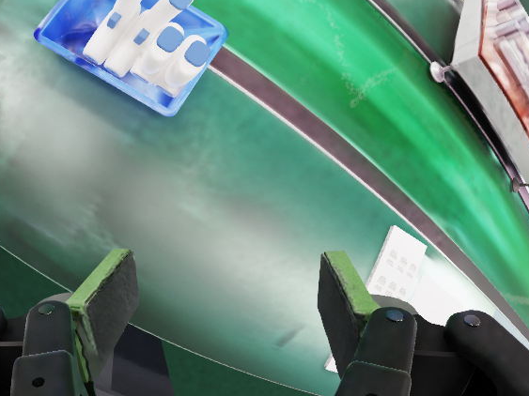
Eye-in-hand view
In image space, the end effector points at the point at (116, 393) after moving down.
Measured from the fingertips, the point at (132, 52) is 0.328 m away.
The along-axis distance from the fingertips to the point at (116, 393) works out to 0.192 m.
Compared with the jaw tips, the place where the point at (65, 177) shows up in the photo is higher.
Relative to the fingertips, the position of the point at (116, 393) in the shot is lower.
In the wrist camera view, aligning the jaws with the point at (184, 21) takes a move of 0.075 m to the left and 0.183 m up.
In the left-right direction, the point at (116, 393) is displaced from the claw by 0.184 m to the left.
